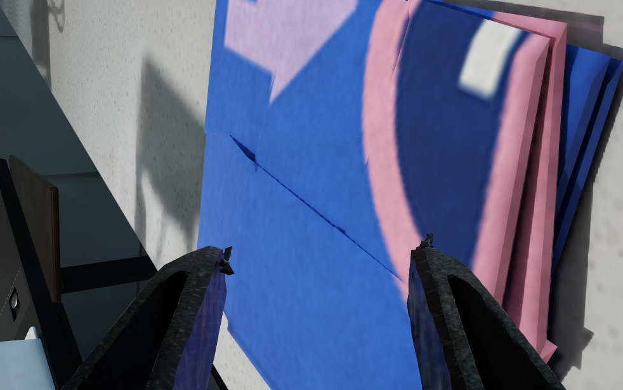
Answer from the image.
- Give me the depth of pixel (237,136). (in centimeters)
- 28.9 cm
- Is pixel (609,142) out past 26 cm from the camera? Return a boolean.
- false
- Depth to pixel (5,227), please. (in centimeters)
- 63.5 cm
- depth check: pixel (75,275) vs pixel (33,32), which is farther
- pixel (75,275)
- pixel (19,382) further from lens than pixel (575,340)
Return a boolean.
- true
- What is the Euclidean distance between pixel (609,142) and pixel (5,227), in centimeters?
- 61.8 cm
